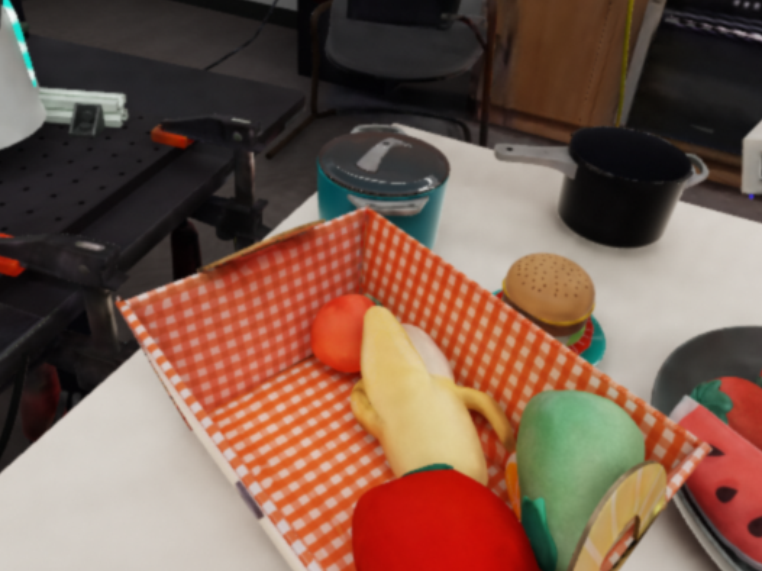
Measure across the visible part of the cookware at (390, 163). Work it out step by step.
Physical size ≈ 11.1 cm
Edge pixels: (318, 163), (448, 163)
Size in the image = 448 - 318 = 130 px
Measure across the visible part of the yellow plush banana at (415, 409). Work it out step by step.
Physical size ≈ 9.8 cm
Edge pixels: (360, 356), (487, 480)
Size in the image = √((487 - 360)² + (480 - 356)²) = 177 px
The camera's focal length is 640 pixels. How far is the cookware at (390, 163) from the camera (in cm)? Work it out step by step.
Distance from the camera = focal length · physical size / size in the image = 640 · 11.1 / 130 = 54.6 cm
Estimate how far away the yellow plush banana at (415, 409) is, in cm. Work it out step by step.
Distance from the camera = focal length · physical size / size in the image = 640 · 9.8 / 177 = 35.4 cm
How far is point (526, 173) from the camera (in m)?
0.73
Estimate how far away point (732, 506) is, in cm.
34.8
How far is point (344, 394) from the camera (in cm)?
42.9
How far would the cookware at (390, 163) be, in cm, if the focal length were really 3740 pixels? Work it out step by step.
Distance from the camera = focal length · physical size / size in the image = 3740 · 11.1 / 130 = 319.3 cm
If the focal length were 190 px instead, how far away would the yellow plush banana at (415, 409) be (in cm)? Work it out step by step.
Distance from the camera = focal length · physical size / size in the image = 190 · 9.8 / 177 = 10.5 cm
